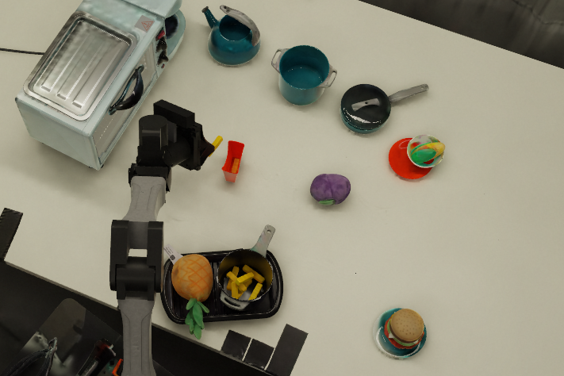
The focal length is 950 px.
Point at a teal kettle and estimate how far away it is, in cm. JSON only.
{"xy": [232, 50], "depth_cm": 215.9}
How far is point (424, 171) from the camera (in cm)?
207.9
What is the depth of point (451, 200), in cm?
206.3
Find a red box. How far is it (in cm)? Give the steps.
Position in the image: (235, 147)
Edges: (227, 180), (237, 141)
Size in the image = sqrt((237 - 227)^2 + (180 - 141)^2) = 40 px
Physical size: about 9.0 cm
Depth = focal length * physical size / size in the image = 950 * 9.0 / 40 = 213.8 cm
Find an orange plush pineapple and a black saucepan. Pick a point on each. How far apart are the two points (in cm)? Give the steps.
Orange plush pineapple: at (187, 278), depth: about 192.7 cm
Black saucepan: at (235, 259), depth: about 198.2 cm
Gap in the image plane: about 10.6 cm
Depth gap = 198.2 - 192.7 = 5.5 cm
Total distance = sqrt(gap in the image plane^2 + depth gap^2) = sqrt(10.6^2 + 5.5^2) = 11.9 cm
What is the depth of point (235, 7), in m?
2.265
